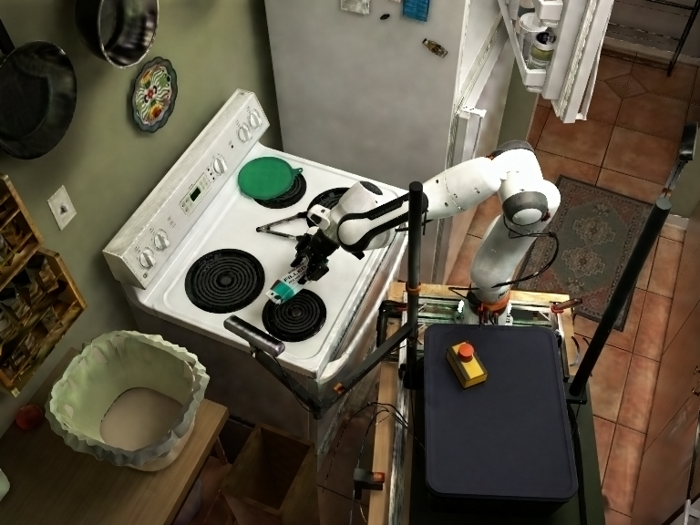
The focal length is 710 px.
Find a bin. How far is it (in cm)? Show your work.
Position in the image: (138, 376)
Opposite edges: (60, 374), (194, 419)
Span in the image = √((194 − 60)² + (419 − 374)²) = 141 px
True span ≈ 36.2 cm
Depth = focal length × true span ÷ span in the image = 710 × 36.2 ÷ 141 = 182.3 cm
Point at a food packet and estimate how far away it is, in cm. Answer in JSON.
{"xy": [286, 281], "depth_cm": 201.8}
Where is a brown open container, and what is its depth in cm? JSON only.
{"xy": [288, 460], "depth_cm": 216.4}
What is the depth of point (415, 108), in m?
2.432
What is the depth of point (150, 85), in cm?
202.2
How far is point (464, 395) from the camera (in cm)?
192.4
